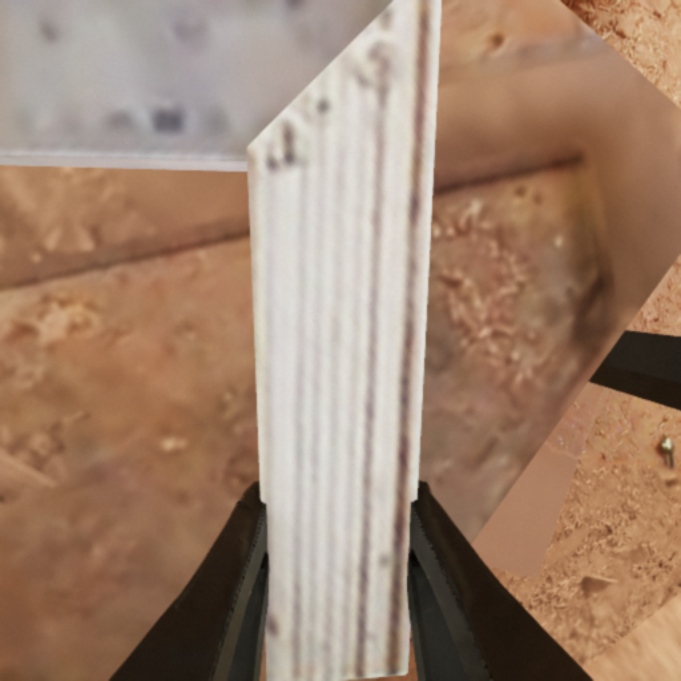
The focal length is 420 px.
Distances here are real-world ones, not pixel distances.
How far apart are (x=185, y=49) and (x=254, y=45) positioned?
1.4cm

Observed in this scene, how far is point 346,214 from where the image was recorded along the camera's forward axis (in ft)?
0.267

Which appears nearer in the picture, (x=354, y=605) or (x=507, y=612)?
(x=507, y=612)

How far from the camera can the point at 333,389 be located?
8.5 cm

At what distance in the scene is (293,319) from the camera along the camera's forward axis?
8.3 centimetres

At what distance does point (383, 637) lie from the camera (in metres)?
0.093

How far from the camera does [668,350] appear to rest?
35.4cm

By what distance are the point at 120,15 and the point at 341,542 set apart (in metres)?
0.115

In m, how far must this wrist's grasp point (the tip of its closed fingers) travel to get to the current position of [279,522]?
0.017

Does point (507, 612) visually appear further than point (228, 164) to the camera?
No

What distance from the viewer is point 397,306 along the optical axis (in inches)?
3.30

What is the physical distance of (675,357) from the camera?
13.50 inches

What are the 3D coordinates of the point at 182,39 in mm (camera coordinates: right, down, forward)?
(-31, -59, 82)

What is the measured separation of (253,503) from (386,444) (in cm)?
3.0

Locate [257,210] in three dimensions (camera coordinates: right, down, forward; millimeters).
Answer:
(-16, -25, 80)

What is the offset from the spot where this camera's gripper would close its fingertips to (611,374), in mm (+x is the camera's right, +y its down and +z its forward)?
(264, -5, 308)

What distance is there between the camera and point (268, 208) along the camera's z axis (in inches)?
3.17

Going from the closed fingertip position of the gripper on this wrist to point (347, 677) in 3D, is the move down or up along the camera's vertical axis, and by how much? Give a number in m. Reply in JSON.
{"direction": "down", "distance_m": 0.038}

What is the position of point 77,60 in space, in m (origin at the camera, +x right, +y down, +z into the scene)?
(-0.052, -0.055, 0.082)

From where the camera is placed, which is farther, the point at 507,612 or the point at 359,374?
the point at 359,374

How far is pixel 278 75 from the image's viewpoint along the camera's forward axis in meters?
0.083

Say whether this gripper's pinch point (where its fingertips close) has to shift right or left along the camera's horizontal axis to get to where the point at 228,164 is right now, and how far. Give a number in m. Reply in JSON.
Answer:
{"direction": "left", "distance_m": 0.023}

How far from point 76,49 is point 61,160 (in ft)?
0.069

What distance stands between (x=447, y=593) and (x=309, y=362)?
0.046 meters
